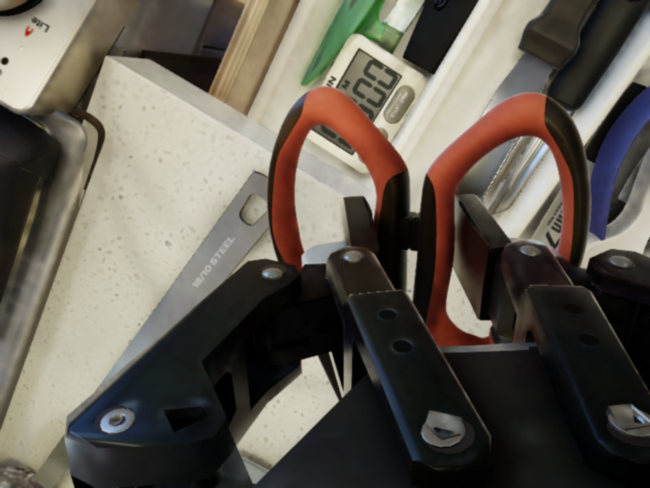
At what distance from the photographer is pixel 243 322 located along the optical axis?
0.10 meters

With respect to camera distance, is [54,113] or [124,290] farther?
[124,290]

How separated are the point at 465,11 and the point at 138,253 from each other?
241 millimetres

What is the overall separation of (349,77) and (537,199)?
146 millimetres

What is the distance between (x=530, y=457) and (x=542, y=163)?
0.32 m

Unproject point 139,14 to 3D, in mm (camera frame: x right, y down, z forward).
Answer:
(-94, -116, 278)

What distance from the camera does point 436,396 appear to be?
79 mm

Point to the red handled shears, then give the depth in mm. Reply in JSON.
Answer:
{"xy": [429, 289], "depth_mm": 157}

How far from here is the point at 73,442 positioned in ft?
0.26

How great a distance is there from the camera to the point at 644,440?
71 mm

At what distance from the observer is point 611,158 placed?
32.9 centimetres

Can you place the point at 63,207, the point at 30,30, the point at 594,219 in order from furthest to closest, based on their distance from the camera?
the point at 594,219 → the point at 63,207 → the point at 30,30

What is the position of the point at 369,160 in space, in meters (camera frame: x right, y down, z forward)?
(0.012, -0.023, 0.153)

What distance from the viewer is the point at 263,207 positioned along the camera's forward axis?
264 millimetres

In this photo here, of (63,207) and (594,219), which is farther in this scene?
(594,219)

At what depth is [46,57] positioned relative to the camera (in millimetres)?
245

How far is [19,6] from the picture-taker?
0.24 meters

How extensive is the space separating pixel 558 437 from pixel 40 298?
0.971 feet
